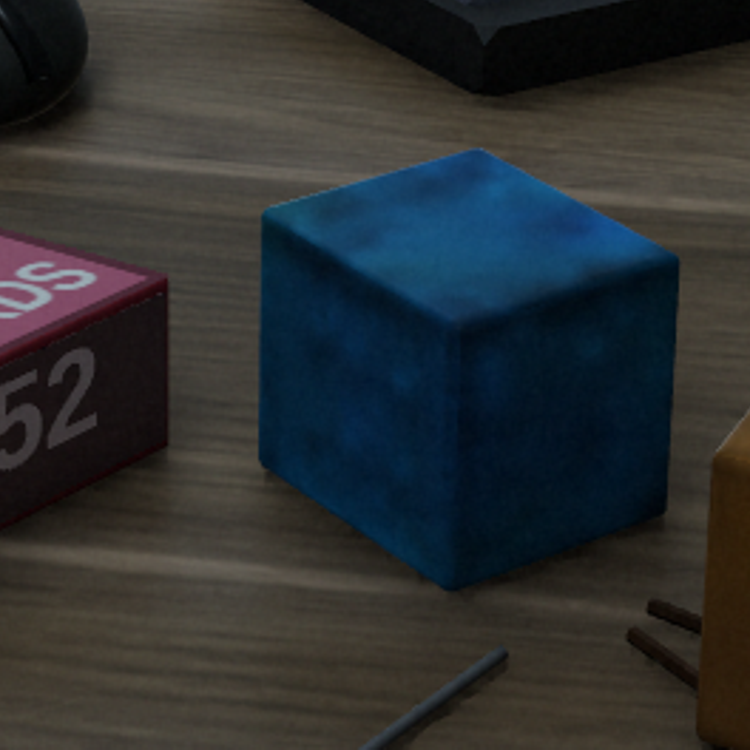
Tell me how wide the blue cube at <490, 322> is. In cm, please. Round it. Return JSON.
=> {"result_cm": 7}
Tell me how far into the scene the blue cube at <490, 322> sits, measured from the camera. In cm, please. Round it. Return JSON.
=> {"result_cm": 65}
